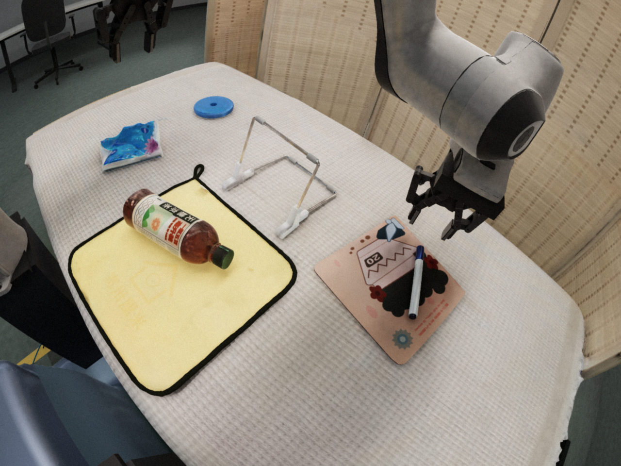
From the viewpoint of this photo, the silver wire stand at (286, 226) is 48 cm away.
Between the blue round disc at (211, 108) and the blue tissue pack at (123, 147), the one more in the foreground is the blue tissue pack.
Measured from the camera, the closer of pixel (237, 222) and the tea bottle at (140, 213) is the tea bottle at (140, 213).
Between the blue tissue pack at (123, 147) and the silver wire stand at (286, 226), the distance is 39 cm.
